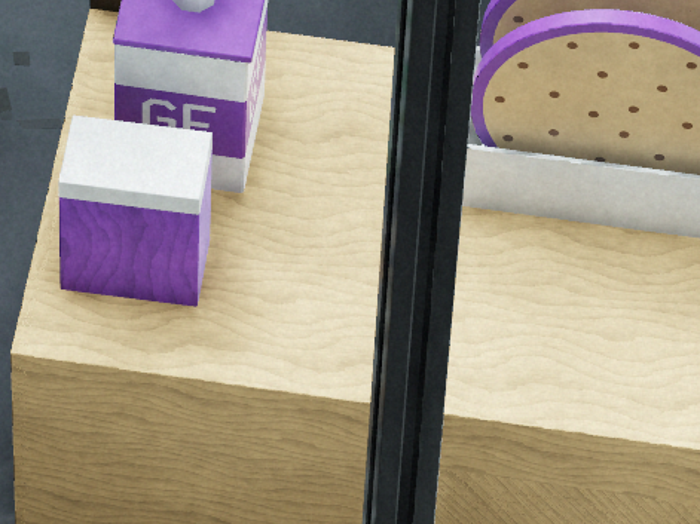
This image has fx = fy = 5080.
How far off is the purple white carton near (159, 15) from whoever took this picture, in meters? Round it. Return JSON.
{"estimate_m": 1.9}

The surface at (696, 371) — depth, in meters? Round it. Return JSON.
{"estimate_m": 1.9}

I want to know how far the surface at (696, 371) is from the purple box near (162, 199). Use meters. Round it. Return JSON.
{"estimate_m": 0.2}

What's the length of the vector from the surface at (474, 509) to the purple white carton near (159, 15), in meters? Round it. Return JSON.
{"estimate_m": 0.2}

